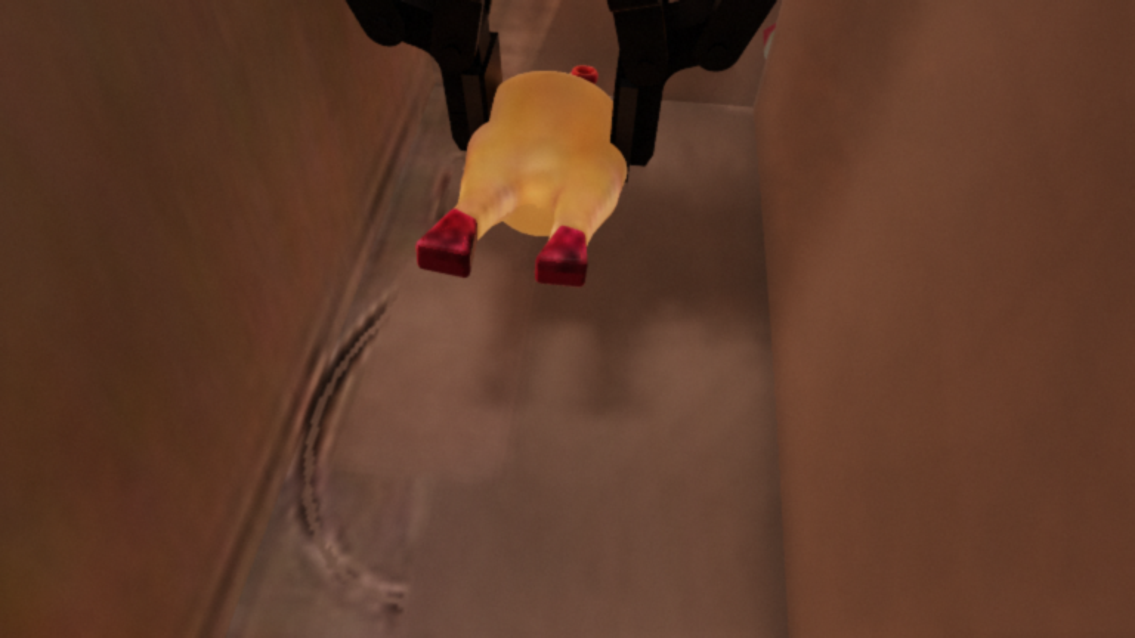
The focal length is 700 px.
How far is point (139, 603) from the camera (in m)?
0.15
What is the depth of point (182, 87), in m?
0.14
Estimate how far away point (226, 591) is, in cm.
18.3
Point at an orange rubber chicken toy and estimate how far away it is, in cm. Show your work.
Pixel: (550, 189)
Edges: (467, 152), (613, 210)
Size in the image = √((613 - 467)² + (210 - 152)²) = 157 px
True size ≈ 4.6 cm
Depth = focal length × true size / size in the image = 700 × 4.6 / 157 = 20.5 cm
